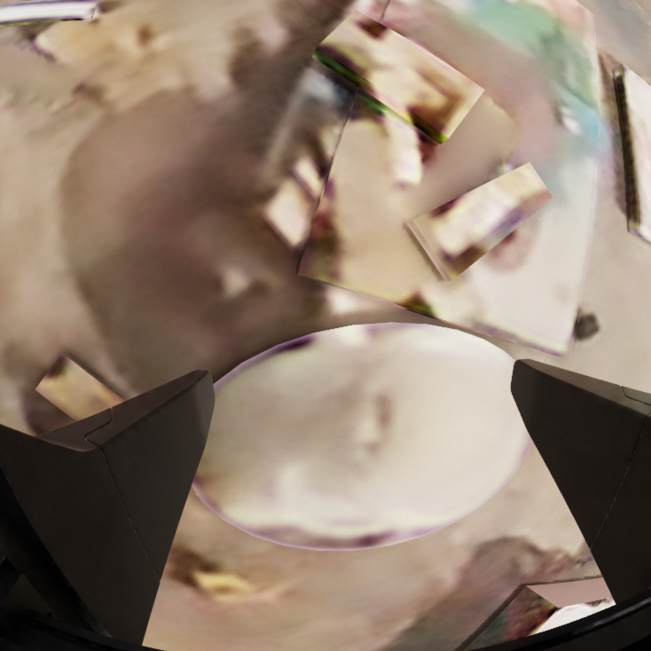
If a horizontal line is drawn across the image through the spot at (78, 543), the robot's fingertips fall above it.
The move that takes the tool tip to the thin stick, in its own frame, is 20 centimetres left, 20 centimetres up and 16 centimetres forward.
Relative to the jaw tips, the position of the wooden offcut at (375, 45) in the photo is higher.
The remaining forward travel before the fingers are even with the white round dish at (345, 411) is 11 centimetres.
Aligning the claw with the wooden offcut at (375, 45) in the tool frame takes 2 centimetres right and 15 centimetres up.
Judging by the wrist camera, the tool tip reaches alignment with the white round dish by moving down.
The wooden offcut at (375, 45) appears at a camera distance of 25 centimetres.
